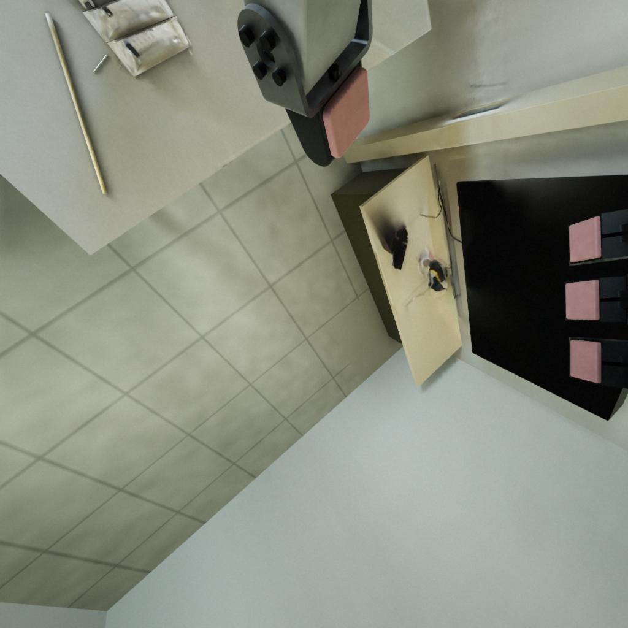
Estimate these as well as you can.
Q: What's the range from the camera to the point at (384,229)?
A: 114cm.
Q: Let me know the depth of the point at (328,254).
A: 160cm.
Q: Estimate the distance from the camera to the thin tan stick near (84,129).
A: 41cm.
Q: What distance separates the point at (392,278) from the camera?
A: 127cm.
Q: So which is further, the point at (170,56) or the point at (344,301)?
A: The point at (344,301).
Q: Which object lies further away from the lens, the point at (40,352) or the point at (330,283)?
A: The point at (330,283).
